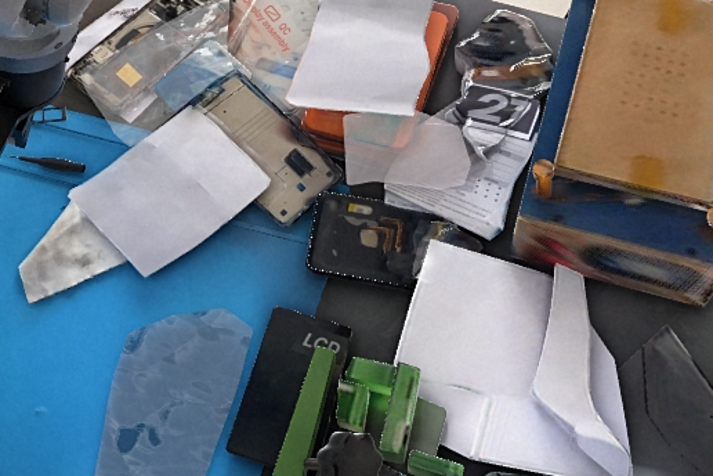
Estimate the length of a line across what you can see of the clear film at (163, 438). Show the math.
True span ~ 8.8 cm
Edges: (105, 419), (212, 455)
Span in the image = sqrt((212 - 105)**2 + (455 - 419)**2) = 113 px
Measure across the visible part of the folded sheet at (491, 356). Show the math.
True span ~ 17.5 cm
Edges: (400, 339), (618, 381)
Span in the image = sqrt((618 - 400)**2 + (381 - 339)**2) = 222 px
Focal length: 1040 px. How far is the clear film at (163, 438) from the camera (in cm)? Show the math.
Depth = focal length * true span / span in the image = 1040 * 8.8 / 113 = 81.0 cm
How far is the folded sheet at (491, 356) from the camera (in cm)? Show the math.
Depth = focal length * true span / span in the image = 1040 * 17.5 / 222 = 82.0 cm
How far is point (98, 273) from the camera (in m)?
0.850
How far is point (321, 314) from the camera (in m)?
0.850
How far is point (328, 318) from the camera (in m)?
0.848
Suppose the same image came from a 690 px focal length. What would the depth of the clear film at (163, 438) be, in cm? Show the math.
Depth = focal length * true span / span in the image = 690 * 8.8 / 113 = 53.7 cm
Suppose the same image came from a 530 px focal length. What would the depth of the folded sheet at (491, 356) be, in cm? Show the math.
Depth = focal length * true span / span in the image = 530 * 17.5 / 222 = 41.8 cm
